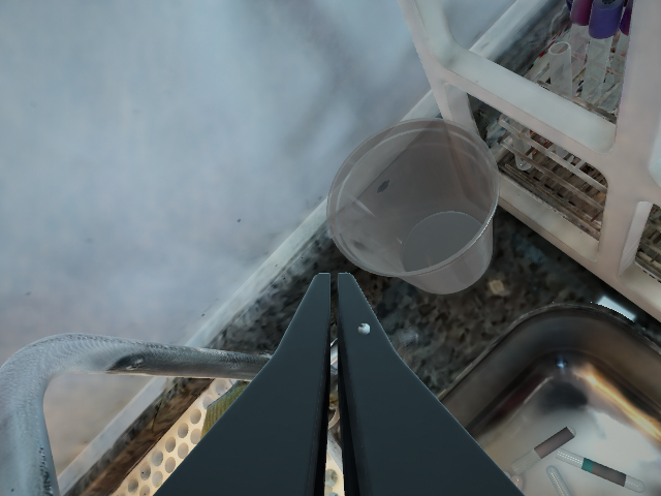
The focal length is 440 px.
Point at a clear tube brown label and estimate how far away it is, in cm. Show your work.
Pixel: (533, 456)
Edges: (513, 470), (575, 428)
Apparent size = sqrt((575 - 513)^2 + (470 - 428)^2) = 75 px
Physical size ≈ 7.8 cm
Distance = focal length * physical size / apparent size = 440 * 7.8 / 75 = 45.8 cm
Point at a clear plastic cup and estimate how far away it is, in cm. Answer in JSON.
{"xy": [421, 217], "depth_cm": 41.1}
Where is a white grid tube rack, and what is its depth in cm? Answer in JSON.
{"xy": [521, 134], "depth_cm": 30.1}
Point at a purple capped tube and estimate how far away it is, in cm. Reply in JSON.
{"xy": [606, 12], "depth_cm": 24.8}
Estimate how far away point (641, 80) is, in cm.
14.4
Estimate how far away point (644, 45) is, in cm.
13.3
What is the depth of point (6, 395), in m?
0.145
